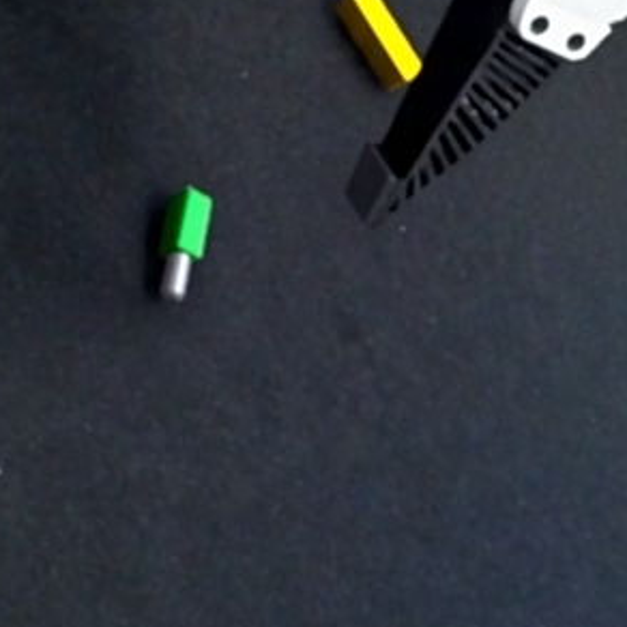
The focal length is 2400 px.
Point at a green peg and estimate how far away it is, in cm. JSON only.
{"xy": [179, 239], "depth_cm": 54.3}
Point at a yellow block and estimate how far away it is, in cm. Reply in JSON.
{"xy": [370, 35], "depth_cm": 61.3}
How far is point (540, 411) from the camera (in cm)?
61.5
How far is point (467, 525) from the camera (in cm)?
58.3
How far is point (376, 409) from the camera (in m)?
0.577
